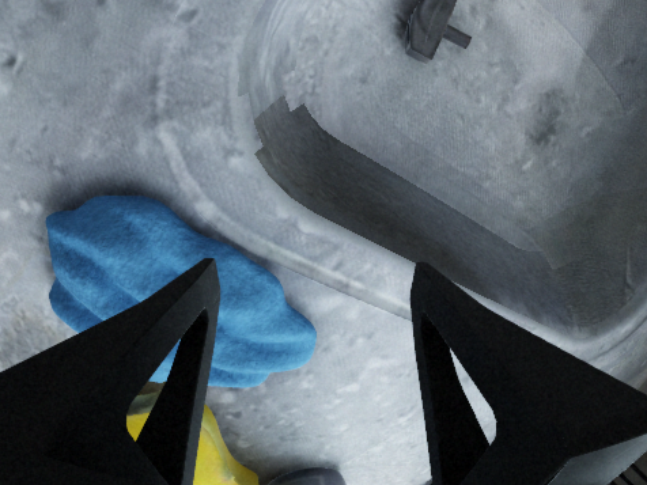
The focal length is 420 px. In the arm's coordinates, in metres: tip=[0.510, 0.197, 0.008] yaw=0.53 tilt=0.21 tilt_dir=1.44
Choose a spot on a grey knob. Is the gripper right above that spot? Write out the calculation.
Grey knob: pixel (424, 44)
Spot straight below the gripper: (299, 201)
Offset right in the picture ≈ 0.076 m
Offset up in the picture ≈ 0.067 m
Picture right, in the arm's axes = (cos(yaw), sin(yaw)) = (cos(0.53), sin(0.53)) = (0.863, 0.506)
Picture up, in the arm's axes = (-sin(yaw), cos(yaw)) = (-0.506, 0.863)
Move = offset right · picture right + offset up · picture up = 0.076 · (0.863, 0.506) + 0.067 · (-0.506, 0.863) = (0.032, 0.096) m
New position = tip + move = (0.510, 0.197) + (0.032, 0.096) = (0.542, 0.293) m
Length of the move = √(0.032² + 0.096²) = 0.101 m
Lined up (within 0.02 m)? 0.101 ≥ 0.02, so no
